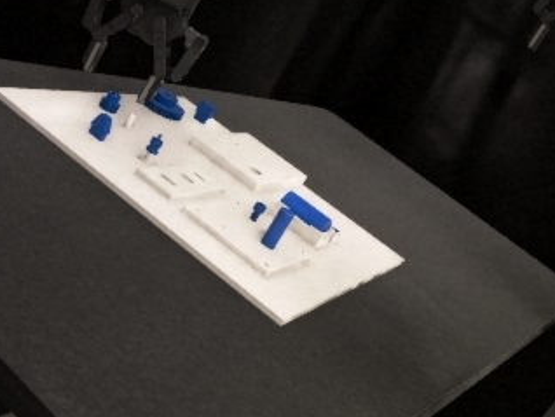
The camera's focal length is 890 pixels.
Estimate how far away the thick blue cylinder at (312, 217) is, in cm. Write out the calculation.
Physical span ≈ 6.3 cm
Edge pixels: (284, 196), (329, 229)
Span in pixels = √((329 - 284)² + (229 - 196)²) = 56 px
Depth = focal length · physical span / span in pixels = 890 · 6.3 / 56 = 100.1 cm
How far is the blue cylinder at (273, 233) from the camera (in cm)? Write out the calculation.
Physical span ≈ 4.5 cm
Edge pixels: (265, 247), (288, 209)
Span in pixels = √((288 - 265)² + (247 - 209)²) = 44 px
Depth = focal length · physical span / span in pixels = 890 · 4.5 / 44 = 91.0 cm
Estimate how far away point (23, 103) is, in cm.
89.9
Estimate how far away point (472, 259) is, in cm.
132.8
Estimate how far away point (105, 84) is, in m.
1.123
